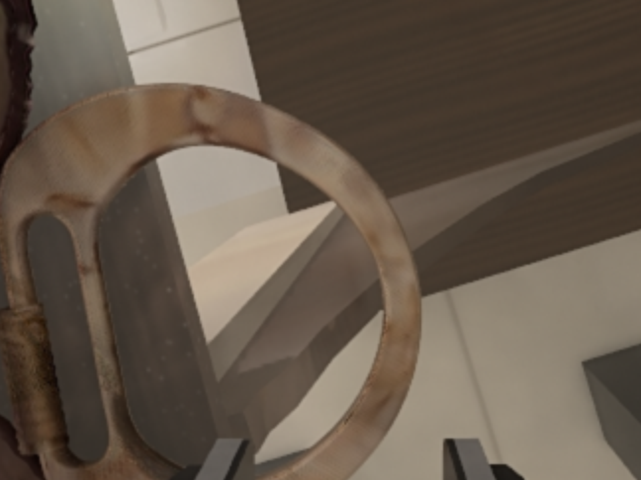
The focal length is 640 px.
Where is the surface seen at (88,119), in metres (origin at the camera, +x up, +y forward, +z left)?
(0.042, 0.215, 0.076)

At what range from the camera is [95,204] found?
21.9 centimetres

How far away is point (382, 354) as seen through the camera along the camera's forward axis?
0.222 meters

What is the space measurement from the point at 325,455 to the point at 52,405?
9.4 centimetres

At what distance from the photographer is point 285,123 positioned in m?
0.211

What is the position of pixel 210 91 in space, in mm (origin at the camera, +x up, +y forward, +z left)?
(51, 211, 36)

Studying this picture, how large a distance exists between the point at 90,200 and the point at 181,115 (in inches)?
1.64

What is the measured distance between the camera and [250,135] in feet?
0.697

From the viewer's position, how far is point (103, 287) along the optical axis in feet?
0.741

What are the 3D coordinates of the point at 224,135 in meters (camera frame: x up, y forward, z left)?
(0.037, 0.213, 0.031)

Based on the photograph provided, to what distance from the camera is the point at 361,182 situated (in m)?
0.213

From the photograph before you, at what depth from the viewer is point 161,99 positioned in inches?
8.36

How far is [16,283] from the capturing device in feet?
0.738

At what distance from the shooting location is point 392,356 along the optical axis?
0.222 meters
